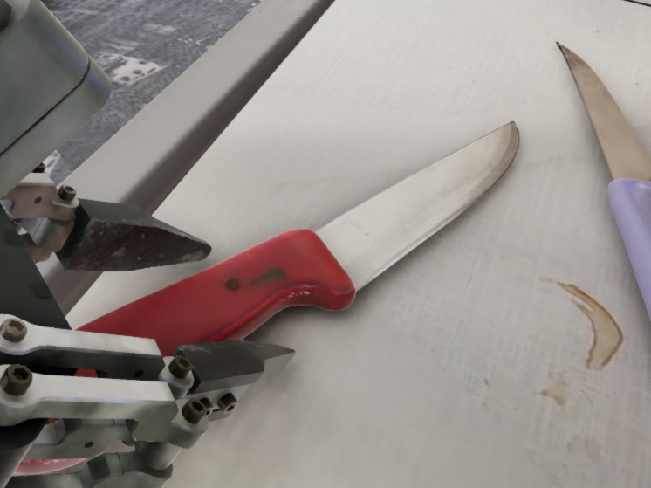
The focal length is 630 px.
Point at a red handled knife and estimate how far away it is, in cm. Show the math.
Pixel: (301, 273)
Edges: (296, 228), (334, 310)
Apparent span = sqrt((334 - 296)^2 + (310 - 228)^2) = 90 px
Real span: about 3.5 cm
Distance from the camera = focal length * real span / apparent span = 630 * 3.5 / 90 = 24.5 cm
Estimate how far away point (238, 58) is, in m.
0.364
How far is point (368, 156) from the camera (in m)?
0.294
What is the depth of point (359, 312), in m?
0.235
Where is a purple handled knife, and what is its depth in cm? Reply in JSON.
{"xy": [631, 186], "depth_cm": 26.4}
